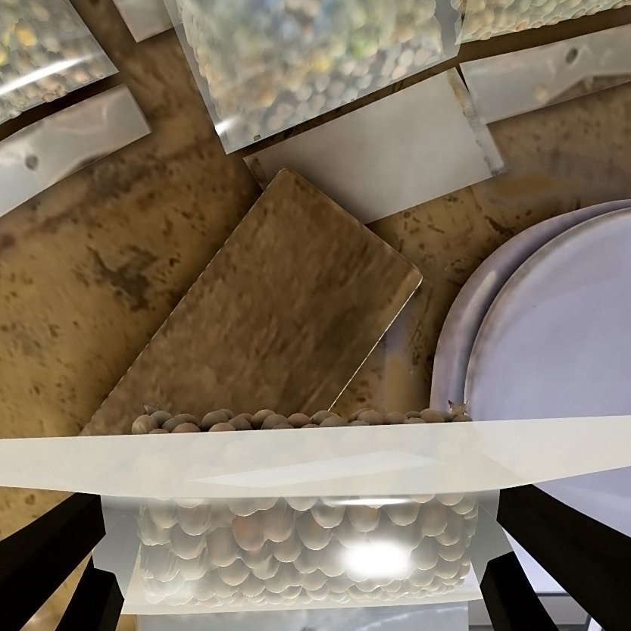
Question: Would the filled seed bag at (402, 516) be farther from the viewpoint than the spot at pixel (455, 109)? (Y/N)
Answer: N

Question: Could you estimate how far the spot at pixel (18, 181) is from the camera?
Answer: 15.9 centimetres

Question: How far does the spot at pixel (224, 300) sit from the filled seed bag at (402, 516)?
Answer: 10.1 centimetres

